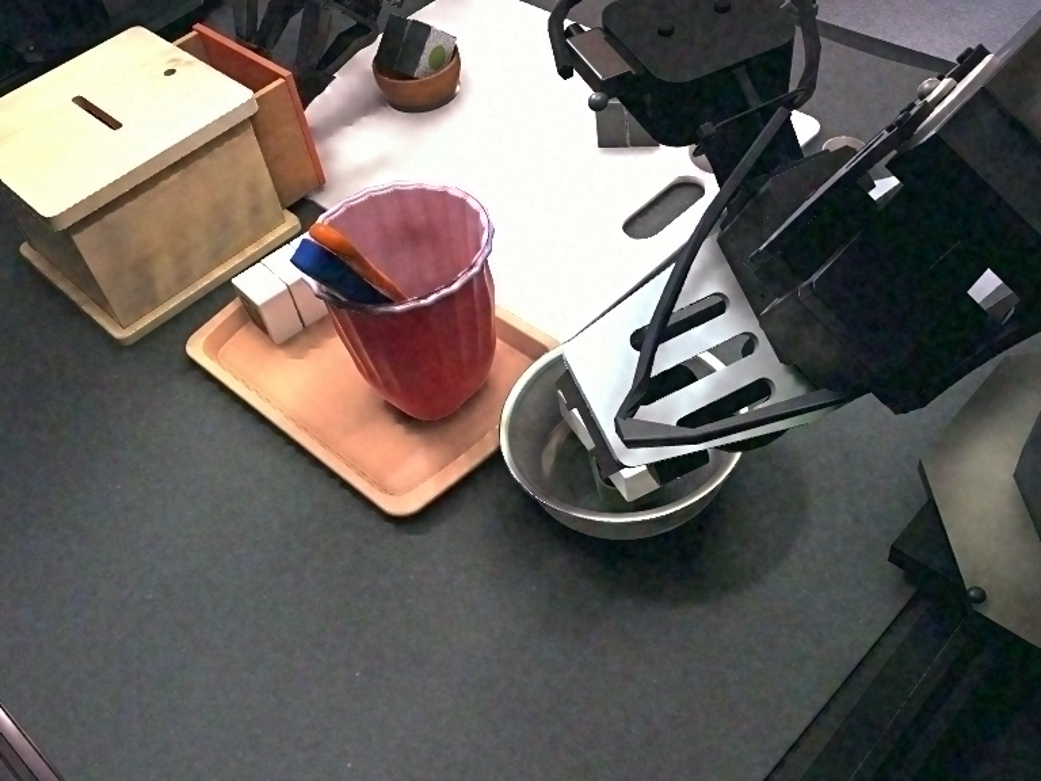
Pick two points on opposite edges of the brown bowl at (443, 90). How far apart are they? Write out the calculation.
Actual span ≈ 6.1 cm
Opposite edges: (380, 88), (459, 74)
Span in pixels = sqrt((459 - 380)^2 + (88 - 74)^2) = 80 px
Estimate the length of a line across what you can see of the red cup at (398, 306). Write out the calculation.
Actual span ≈ 12.5 cm
Opposite edges: (396, 180), (400, 409)
Span in pixels = sqrt((400 - 396)^2 + (409 - 180)^2) = 229 px
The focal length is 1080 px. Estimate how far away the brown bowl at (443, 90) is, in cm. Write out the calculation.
Depth = focal length * actual span / span in pixels = 1080 * 6.1 / 80 = 82.3 cm
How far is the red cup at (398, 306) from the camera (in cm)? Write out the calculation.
Depth = focal length * actual span / span in pixels = 1080 * 12.5 / 229 = 59.0 cm
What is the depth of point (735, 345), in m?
0.633
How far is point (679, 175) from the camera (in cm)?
73.1
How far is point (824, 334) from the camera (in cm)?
26.3
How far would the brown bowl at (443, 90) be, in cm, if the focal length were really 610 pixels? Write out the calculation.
Depth = focal length * actual span / span in pixels = 610 * 6.1 / 80 = 46.5 cm
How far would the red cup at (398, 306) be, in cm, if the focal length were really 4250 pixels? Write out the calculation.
Depth = focal length * actual span / span in pixels = 4250 * 12.5 / 229 = 232.0 cm
